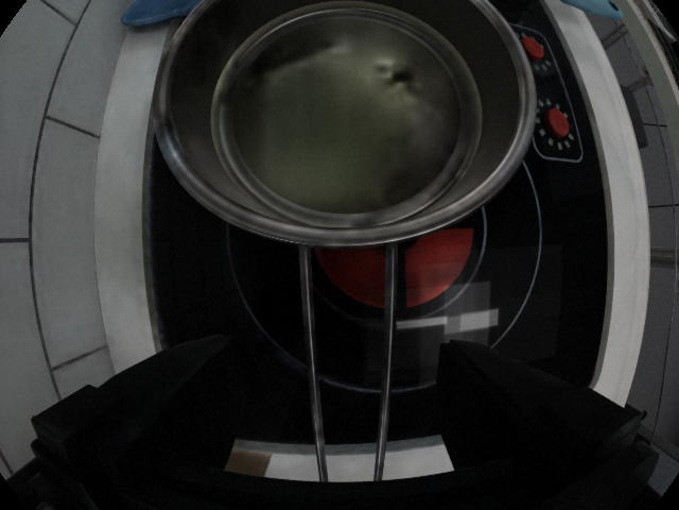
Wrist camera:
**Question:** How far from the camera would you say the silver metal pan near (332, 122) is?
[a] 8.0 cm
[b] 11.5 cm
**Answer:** a

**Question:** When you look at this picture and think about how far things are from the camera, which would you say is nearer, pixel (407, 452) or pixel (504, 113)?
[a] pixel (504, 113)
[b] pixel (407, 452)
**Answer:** a

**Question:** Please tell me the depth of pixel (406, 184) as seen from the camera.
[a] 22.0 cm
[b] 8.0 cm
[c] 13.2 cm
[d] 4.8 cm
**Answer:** b

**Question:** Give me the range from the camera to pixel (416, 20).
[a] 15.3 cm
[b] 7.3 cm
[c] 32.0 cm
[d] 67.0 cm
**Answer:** b

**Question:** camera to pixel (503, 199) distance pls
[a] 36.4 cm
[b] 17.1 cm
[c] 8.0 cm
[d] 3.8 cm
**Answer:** c

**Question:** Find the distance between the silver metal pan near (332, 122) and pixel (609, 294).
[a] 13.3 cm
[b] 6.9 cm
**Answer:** a

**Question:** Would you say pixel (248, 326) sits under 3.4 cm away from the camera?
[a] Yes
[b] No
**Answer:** b

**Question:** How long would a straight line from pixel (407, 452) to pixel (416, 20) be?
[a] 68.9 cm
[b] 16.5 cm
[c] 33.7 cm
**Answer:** b

